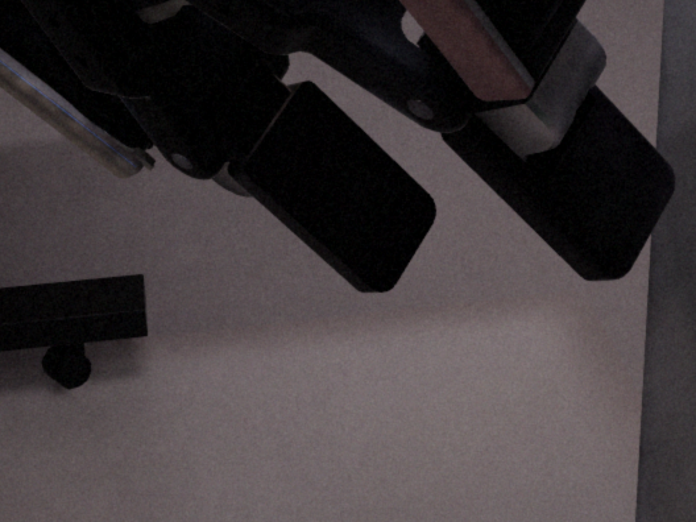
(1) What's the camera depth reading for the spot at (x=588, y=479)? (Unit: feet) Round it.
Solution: 4
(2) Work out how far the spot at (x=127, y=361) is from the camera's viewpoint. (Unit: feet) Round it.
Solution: 5
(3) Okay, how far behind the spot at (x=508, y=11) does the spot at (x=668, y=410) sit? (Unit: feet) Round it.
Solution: 1
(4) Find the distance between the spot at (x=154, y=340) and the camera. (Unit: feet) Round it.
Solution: 5
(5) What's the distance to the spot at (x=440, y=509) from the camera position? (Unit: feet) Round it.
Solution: 4
